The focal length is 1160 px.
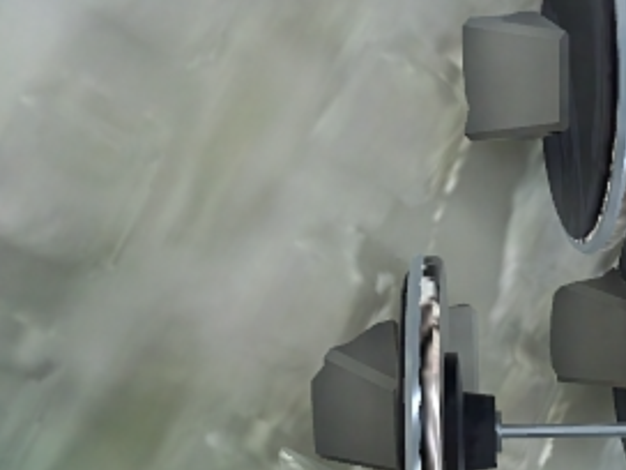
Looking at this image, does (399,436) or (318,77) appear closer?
(399,436)

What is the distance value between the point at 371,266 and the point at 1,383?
0.045m

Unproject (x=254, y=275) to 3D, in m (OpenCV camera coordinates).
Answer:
(-0.006, 0.005, 0.131)

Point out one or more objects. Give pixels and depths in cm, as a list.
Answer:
- shiny metal disc (429,376): 10.9 cm

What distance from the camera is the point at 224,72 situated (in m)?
0.126

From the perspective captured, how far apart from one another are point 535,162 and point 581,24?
29mm

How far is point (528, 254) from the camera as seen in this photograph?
0.494 feet

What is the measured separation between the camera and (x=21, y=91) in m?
0.116

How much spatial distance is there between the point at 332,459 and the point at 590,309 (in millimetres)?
40

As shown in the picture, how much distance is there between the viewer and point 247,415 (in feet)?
0.435

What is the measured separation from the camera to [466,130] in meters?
0.143

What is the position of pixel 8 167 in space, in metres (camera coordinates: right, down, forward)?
(-0.029, -0.006, 0.114)

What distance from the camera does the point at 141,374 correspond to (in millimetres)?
125

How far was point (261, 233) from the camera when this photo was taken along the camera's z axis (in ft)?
0.429

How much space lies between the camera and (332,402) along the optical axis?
0.437ft

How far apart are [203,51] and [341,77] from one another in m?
0.018
